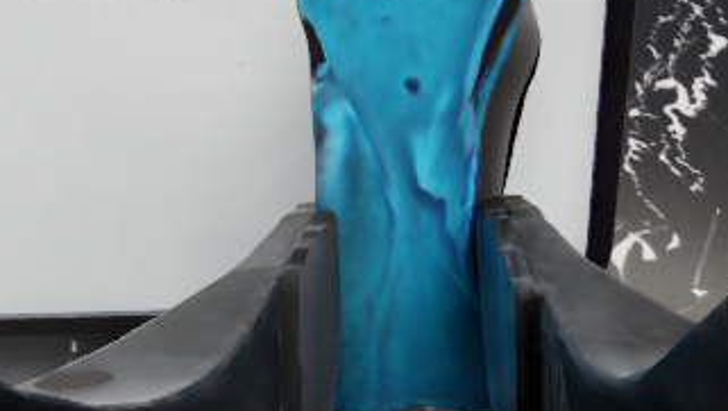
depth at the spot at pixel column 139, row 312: 22.0 cm
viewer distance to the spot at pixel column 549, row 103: 18.9 cm
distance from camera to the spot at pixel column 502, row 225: 12.2 cm
